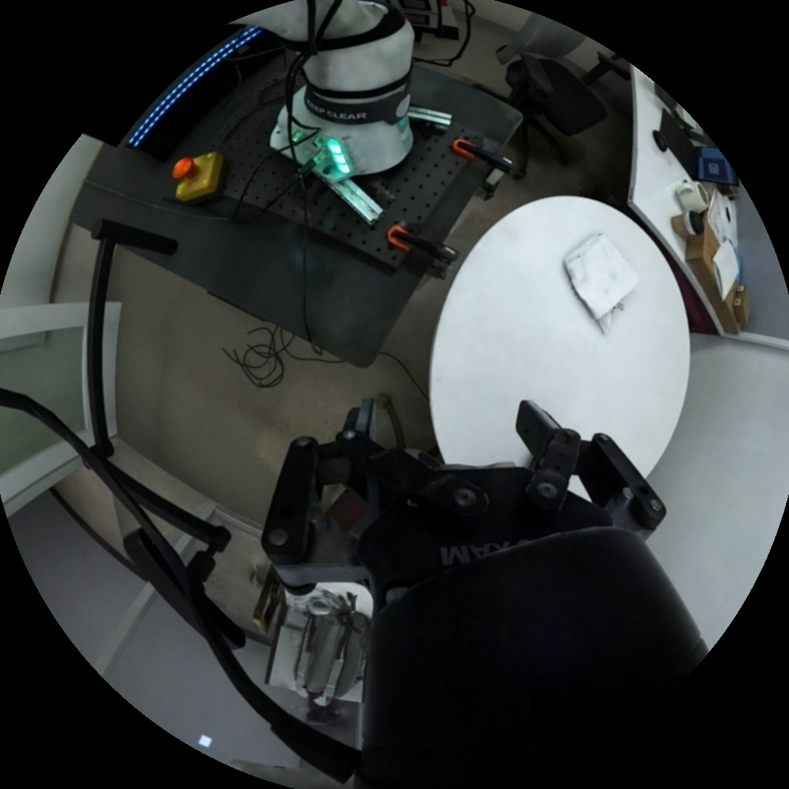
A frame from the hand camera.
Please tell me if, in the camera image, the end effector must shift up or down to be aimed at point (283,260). up
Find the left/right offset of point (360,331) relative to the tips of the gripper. 85 mm to the left
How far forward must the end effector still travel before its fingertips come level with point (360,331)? 258 mm
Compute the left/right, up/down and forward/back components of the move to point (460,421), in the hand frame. 100 mm to the right, then 204 mm down, then 339 mm forward
